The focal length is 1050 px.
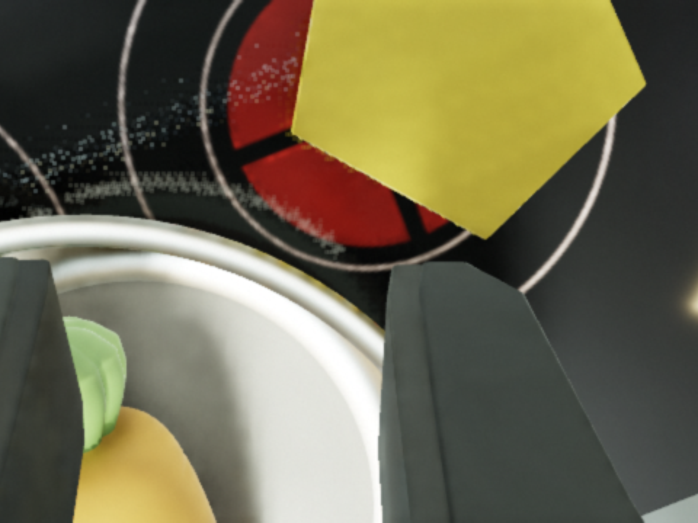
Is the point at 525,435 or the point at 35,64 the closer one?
the point at 525,435

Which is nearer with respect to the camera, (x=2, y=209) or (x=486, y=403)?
(x=486, y=403)

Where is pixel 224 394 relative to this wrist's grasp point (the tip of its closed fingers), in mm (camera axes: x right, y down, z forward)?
(-12, 18, 95)

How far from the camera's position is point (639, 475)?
0.672 ft

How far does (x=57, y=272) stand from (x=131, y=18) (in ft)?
0.159

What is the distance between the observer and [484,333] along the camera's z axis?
87 mm

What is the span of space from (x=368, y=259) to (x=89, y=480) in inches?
2.62

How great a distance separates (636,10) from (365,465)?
0.098m

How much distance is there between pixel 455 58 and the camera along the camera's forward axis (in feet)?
0.383

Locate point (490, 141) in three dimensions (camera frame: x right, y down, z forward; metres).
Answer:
(0.016, -0.013, 0.118)

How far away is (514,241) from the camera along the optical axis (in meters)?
0.197

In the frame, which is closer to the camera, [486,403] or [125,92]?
[486,403]

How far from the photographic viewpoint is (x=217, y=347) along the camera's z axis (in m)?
0.195

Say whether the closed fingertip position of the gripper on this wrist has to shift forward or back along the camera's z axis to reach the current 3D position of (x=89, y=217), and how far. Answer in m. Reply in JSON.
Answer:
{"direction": "forward", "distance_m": 0.039}

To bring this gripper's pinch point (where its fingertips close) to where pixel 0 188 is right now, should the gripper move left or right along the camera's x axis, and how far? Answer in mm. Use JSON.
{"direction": "left", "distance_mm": 52}

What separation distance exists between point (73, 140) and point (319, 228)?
0.157ft

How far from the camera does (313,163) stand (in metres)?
0.193

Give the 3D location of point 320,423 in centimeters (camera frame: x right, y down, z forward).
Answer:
(-0.5, 3.1, 19.8)

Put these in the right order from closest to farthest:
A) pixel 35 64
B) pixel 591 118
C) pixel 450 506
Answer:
pixel 450 506 → pixel 591 118 → pixel 35 64

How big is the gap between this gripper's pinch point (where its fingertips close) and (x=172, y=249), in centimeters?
4.4

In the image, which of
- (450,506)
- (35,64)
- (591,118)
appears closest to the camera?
(450,506)

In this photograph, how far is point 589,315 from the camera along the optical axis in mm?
200

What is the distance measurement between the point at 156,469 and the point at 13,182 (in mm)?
62

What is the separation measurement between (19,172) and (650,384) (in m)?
0.125

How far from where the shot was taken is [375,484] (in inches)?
7.90

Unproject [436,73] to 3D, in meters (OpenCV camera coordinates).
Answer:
(0.010, -0.021, 0.117)

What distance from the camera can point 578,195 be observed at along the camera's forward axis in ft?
0.646
